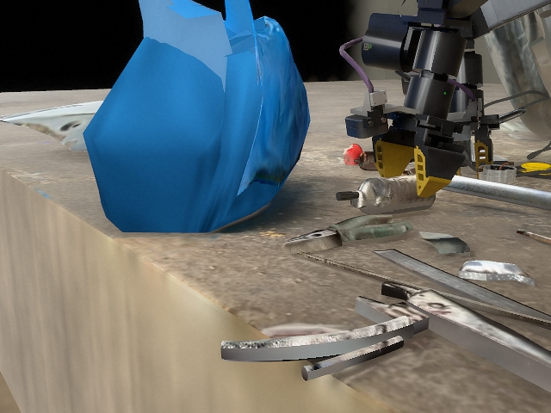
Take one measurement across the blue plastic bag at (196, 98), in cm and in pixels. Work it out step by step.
Physical span: about 25.5 cm
Edge pixels: (196, 2), (196, 233)
Apparent span = 233 - 2 = 231 px
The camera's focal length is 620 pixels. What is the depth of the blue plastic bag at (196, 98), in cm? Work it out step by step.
Depth = focal length * physical span / apparent span = 620 * 25.5 / 231 = 68.4 cm
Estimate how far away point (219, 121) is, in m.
0.700
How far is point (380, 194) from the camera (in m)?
0.765
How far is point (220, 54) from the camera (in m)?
0.684
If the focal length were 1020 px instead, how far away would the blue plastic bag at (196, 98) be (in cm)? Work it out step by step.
Depth = focal length * physical span / apparent span = 1020 * 25.5 / 231 = 112.6 cm
